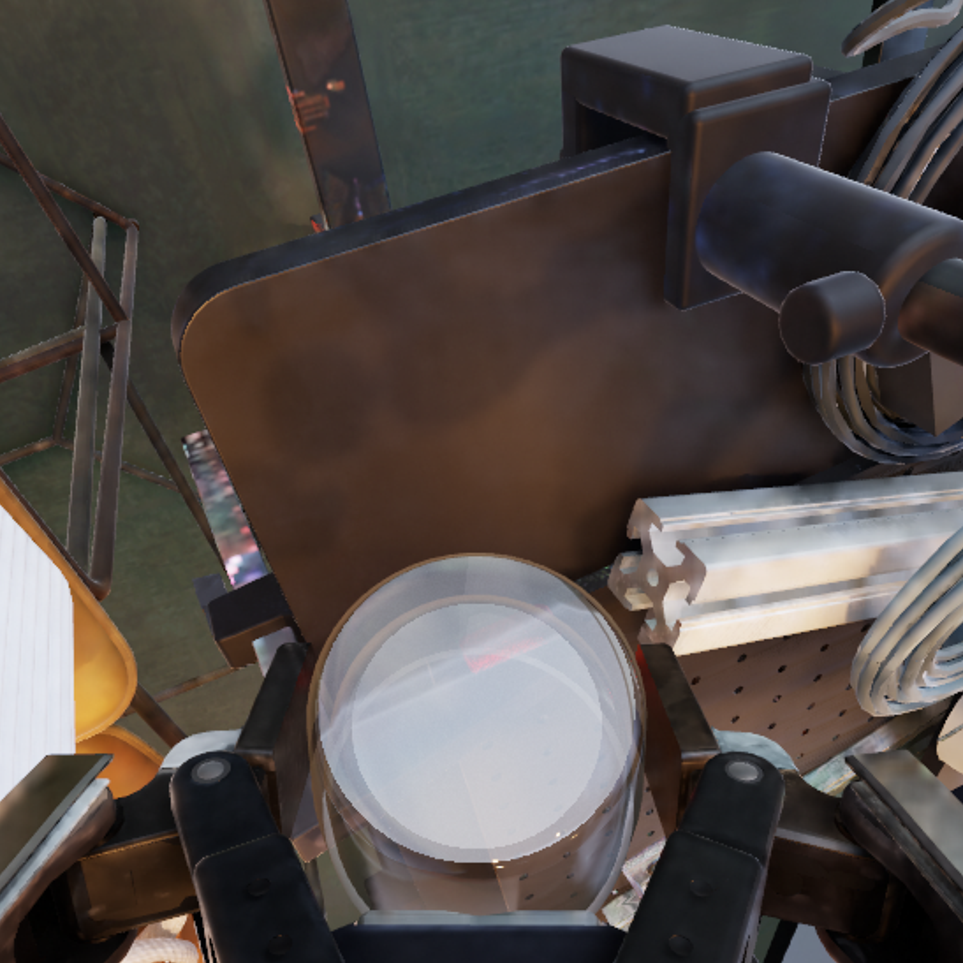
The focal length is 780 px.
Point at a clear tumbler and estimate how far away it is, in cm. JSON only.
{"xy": [520, 705], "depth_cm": 13.3}
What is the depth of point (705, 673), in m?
0.357
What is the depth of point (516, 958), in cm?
9.0
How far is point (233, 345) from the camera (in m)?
0.191
